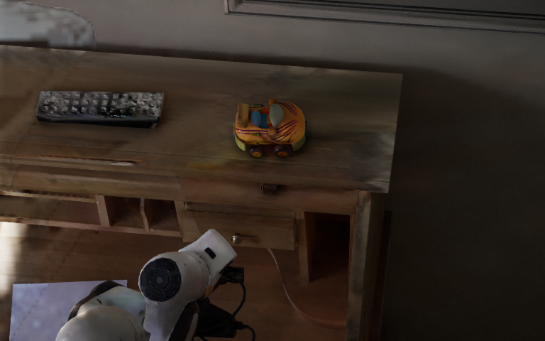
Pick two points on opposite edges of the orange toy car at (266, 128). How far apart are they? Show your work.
Real span ~ 12.4 cm
Edge pixels: (233, 129), (307, 127)
Apparent span = sqrt((307 - 233)**2 + (129 - 127)**2) = 74 px
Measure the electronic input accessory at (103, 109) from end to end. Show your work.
Real span ~ 21.9 cm
Edge pixels: (36, 108), (161, 110)
Apparent span = sqrt((161 - 36)**2 + (110 - 108)**2) = 125 px
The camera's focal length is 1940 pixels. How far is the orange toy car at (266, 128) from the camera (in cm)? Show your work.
Depth = focal length * real span / apparent span = 1940 * 12.4 / 74 = 325.1 cm
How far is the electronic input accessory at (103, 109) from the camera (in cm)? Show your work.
Depth = focal length * real span / apparent span = 1940 * 21.9 / 125 = 339.9 cm
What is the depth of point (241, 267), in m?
3.317
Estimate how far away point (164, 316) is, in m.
3.088
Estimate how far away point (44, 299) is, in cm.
363.5
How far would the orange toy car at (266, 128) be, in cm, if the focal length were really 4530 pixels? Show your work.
Depth = focal length * real span / apparent span = 4530 * 12.4 / 74 = 759.1 cm
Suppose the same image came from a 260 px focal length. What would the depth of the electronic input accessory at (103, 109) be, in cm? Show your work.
Depth = focal length * real span / apparent span = 260 * 21.9 / 125 = 45.6 cm
